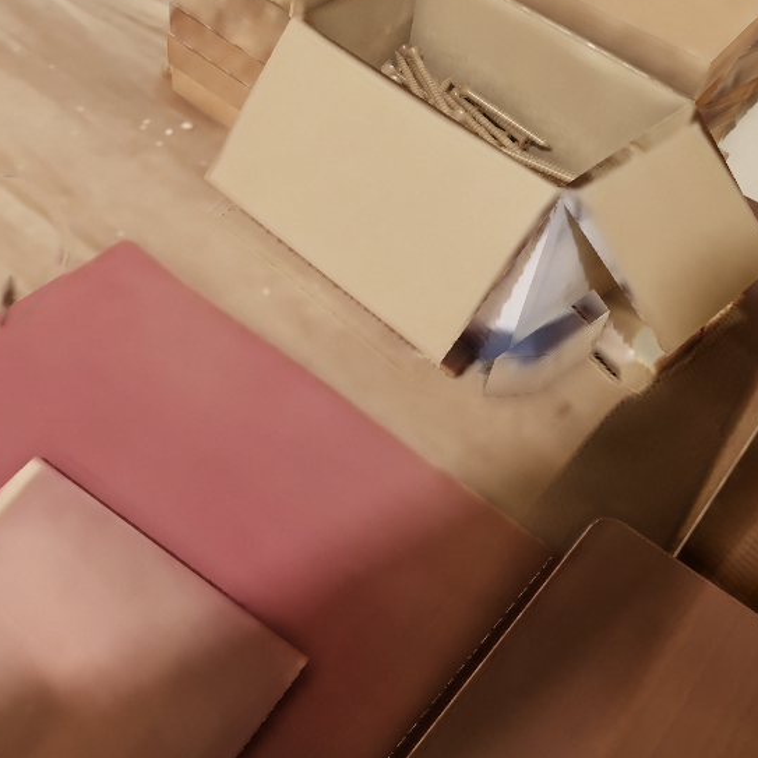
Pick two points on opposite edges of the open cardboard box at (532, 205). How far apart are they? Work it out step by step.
Physical size ≈ 19.1 cm
Edges: (289, 11), (693, 334)
Size in the image = √((693 - 289)² + (334 - 11)²) = 517 px
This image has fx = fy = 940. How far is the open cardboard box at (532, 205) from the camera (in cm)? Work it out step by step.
Distance from the camera = focal length × physical size / size in the image = 940 × 19.1 / 517 = 34.7 cm
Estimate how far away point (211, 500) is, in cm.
32.1
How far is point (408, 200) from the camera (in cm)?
33.4
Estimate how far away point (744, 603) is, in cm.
29.1
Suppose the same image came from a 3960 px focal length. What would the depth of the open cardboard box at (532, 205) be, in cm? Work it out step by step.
Distance from the camera = focal length × physical size / size in the image = 3960 × 19.1 / 517 = 146.3 cm
